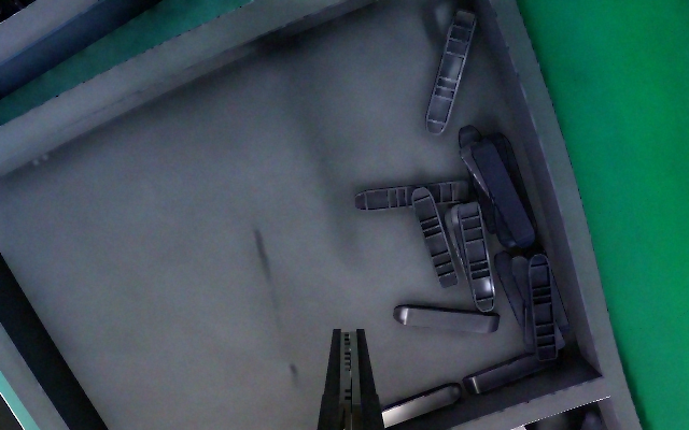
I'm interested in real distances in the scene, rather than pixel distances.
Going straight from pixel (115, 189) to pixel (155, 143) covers 3 cm.
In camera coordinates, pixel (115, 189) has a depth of 23 cm.
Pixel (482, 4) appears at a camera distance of 20 cm.
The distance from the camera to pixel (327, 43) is 21 cm.
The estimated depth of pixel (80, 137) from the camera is 22 cm.
